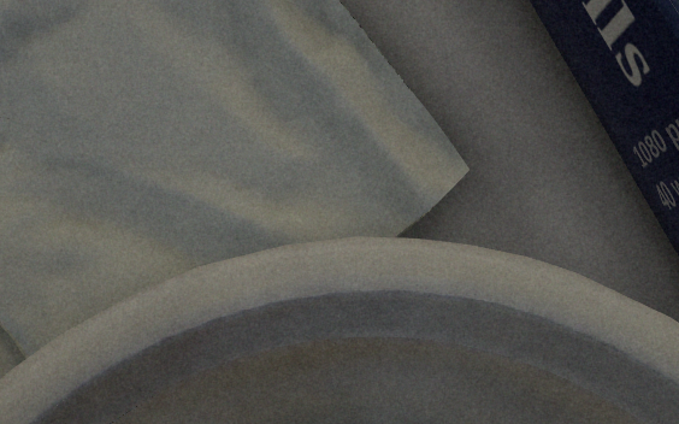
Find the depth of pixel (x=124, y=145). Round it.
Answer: 20 cm
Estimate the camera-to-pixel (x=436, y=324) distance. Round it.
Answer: 15 cm
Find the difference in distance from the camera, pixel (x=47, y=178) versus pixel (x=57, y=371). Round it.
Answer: 6 cm
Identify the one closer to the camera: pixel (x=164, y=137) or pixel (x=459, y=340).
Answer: pixel (x=459, y=340)
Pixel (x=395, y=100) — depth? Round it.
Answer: 19 cm
